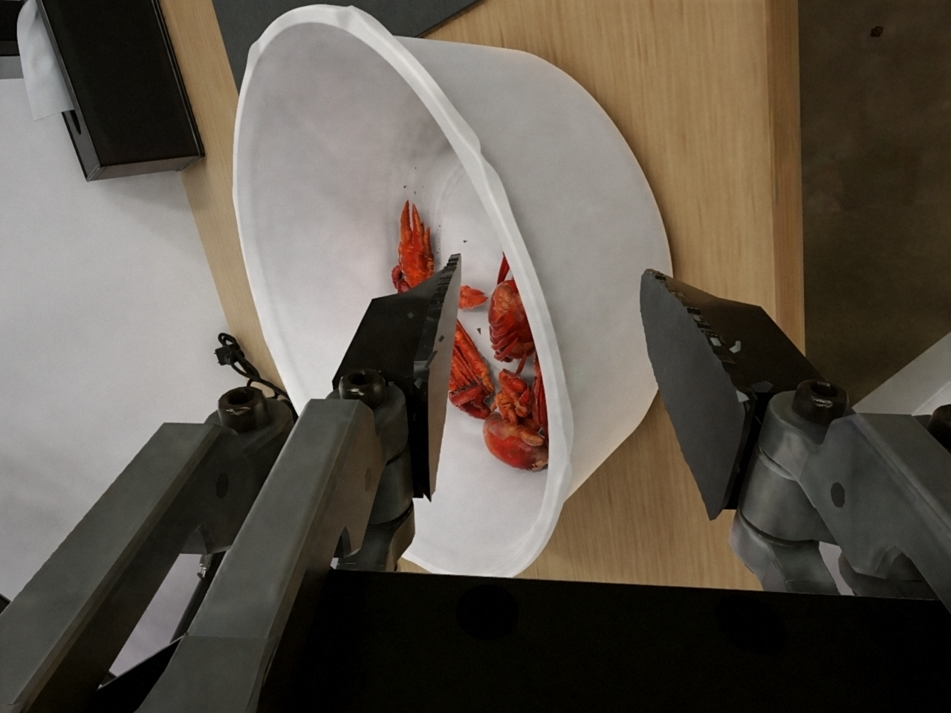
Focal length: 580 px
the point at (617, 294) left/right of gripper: Right
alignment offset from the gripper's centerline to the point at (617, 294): Right: 2.7 cm, down: 2.6 cm
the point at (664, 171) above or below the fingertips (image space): Above
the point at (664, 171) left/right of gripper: Right
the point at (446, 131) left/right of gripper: Left
